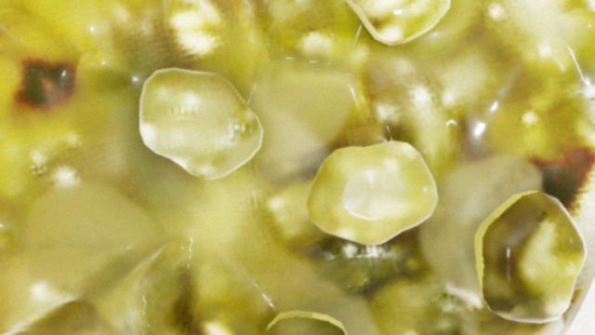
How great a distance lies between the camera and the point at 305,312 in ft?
0.383

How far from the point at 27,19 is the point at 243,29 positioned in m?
0.054

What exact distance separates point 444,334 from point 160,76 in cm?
9.0

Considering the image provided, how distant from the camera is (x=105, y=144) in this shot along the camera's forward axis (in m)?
0.121

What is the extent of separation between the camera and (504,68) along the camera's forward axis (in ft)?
0.387

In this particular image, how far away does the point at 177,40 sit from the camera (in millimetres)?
119

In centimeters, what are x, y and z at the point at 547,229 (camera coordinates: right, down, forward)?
(5.5, 1.4, 10.9)

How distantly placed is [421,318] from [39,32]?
0.115 m

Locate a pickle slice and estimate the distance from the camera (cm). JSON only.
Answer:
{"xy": [545, 246], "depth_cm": 10.9}

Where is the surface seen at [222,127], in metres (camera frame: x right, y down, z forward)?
(-0.017, -0.009, 0.111)

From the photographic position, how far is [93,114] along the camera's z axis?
0.122 meters

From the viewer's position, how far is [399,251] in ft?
0.392

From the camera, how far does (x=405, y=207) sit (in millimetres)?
110

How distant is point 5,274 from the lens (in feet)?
0.380

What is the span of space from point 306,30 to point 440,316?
0.244 feet
